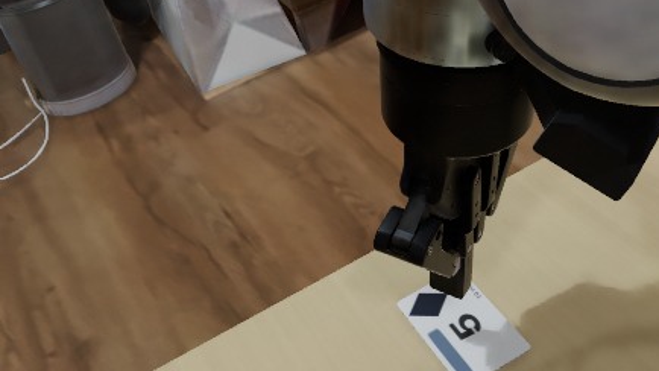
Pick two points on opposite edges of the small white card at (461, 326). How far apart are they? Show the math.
True span ≈ 4.9 cm
Edge pixels: (431, 351), (491, 304)
Span in the image = sqrt((491 - 431)^2 + (351 - 304)^2) = 76 px
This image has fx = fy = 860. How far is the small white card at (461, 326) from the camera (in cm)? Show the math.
Depth = focal length * true span / span in the image = 860 * 4.9 / 76 = 55.4 cm
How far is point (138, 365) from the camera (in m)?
1.196
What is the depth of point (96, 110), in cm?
181.3
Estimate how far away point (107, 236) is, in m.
1.451
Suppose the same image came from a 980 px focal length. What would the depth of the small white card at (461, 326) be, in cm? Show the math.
Depth = focal length * true span / span in the image = 980 * 4.9 / 76 = 63.2 cm
